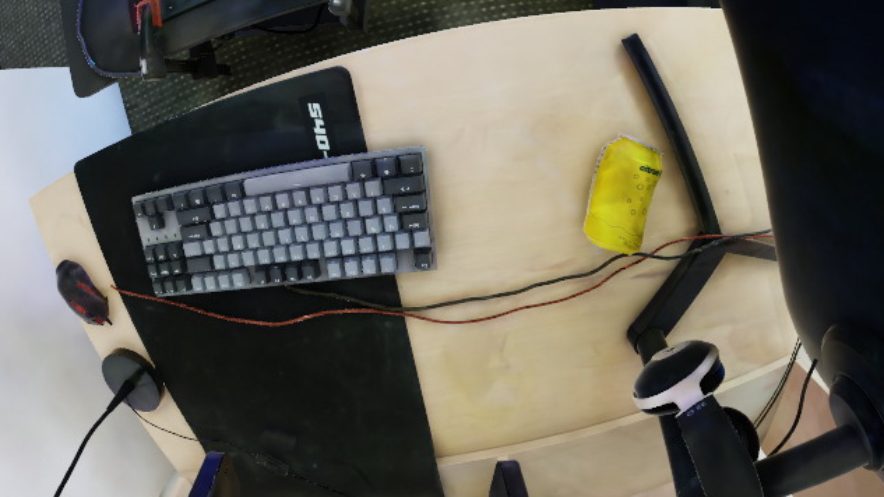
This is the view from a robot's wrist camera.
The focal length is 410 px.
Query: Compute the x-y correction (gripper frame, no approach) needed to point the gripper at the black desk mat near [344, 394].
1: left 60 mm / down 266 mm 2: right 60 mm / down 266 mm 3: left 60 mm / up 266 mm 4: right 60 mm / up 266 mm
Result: 1
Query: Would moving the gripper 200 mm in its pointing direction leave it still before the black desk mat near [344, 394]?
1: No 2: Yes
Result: 2
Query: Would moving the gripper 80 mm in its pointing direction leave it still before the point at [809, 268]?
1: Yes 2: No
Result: 1
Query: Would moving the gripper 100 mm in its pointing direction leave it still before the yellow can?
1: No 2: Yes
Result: 2
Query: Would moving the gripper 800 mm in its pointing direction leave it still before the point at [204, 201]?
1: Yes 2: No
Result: 2
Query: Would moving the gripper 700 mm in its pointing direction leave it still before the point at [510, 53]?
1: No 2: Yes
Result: 1
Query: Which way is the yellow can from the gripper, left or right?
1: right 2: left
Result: 1
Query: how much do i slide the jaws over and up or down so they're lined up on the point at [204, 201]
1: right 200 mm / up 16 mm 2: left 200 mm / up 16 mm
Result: 2
